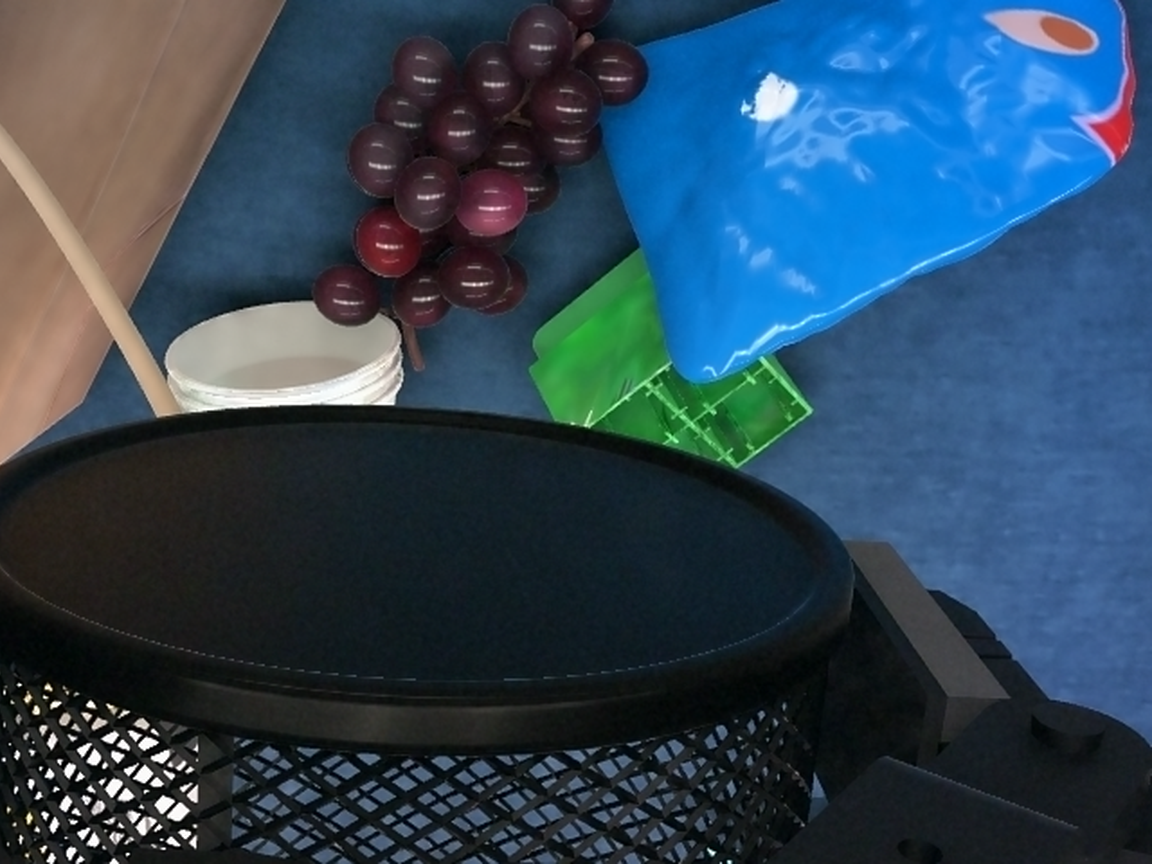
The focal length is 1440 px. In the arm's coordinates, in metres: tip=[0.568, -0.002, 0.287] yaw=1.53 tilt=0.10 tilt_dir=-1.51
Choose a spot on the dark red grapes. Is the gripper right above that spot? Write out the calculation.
Dark red grapes: at (542, 103)
Spot straight below the gripper: (532, 183)
Offset right in the picture ≈ 0.002 m
Offset up in the picture ≈ 0.026 m
Picture right, in the arm's axes = (cos(yaw), sin(yaw)) = (cos(1.53), sin(1.53)) = (0.041, 0.999)
Picture up, in the arm's axes = (-sin(yaw), cos(yaw)) = (-0.999, 0.041)
Move = offset right × picture right + offset up × picture up = 0.002 × (0.041, 0.999) + 0.026 × (-0.999, 0.041) = (-0.026, 0.003) m
Goal = tip + move = (0.568, -0.002) + (-0.026, 0.003) = (0.542, 0.001) m
Length of the move = √((-0.026)² + 0.003²) = 0.026 m
Lined up (within 0.02 m)? 0.026 ≥ 0.02, so no
